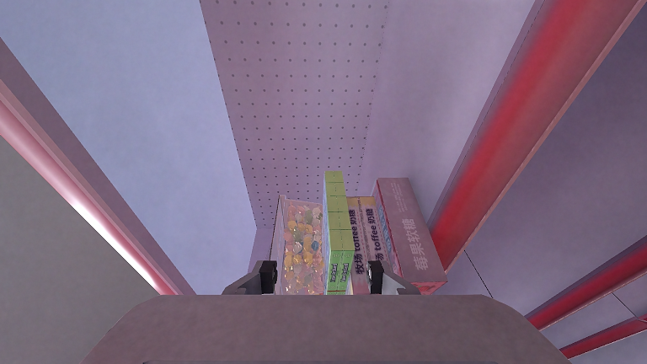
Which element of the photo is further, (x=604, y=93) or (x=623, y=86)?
(x=604, y=93)

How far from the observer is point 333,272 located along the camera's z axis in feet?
0.687

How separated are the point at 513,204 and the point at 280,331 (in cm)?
55.7

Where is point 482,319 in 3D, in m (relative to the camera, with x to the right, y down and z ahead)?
(0.076, 0.066, 0.110)

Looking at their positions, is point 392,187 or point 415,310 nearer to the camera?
point 415,310

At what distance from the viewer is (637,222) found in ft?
0.963

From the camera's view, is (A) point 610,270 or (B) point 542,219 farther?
(B) point 542,219

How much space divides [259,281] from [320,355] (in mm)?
79

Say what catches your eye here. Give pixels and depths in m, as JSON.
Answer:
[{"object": "green gum box", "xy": [339, 271], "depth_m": 0.209}, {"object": "red candy box", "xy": [407, 249], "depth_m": 0.215}]

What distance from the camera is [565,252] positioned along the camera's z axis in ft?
1.237

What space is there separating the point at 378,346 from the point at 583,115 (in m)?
0.486

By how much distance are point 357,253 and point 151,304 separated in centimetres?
16.6

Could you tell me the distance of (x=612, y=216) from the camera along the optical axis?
318mm

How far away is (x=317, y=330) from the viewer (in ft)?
0.342

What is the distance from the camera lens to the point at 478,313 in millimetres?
113

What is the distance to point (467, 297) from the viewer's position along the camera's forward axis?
0.406 feet

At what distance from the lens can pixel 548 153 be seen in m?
0.404

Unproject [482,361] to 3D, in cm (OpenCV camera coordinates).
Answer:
(6.4, 7.2, 9.1)
